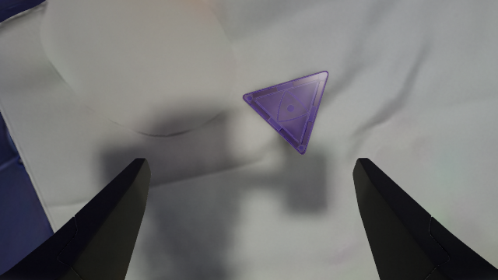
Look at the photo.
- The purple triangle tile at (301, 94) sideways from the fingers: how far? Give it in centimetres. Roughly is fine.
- Right: 4 cm
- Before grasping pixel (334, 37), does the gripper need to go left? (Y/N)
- N
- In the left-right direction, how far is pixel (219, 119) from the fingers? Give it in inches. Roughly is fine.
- Left: 1 in
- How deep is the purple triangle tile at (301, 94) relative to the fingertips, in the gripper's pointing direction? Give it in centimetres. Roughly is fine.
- 12 cm
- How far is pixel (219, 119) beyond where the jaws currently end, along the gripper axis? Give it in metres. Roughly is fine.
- 0.12 m
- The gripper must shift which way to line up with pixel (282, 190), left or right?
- Right
